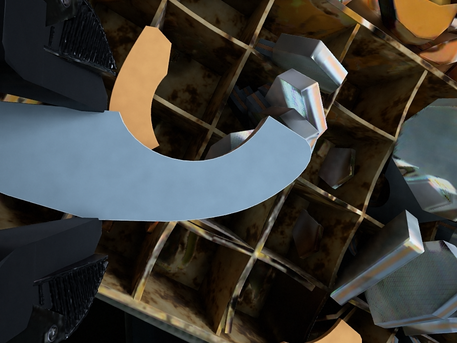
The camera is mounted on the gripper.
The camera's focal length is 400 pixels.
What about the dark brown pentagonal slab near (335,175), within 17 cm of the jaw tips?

No.

